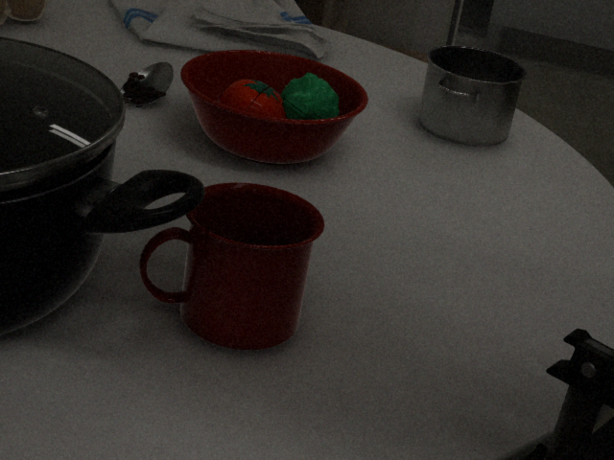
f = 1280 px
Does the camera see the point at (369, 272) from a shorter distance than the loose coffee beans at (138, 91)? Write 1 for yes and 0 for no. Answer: 1
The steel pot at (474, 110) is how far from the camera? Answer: 117.1 cm
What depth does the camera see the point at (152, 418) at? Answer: 74.6 cm
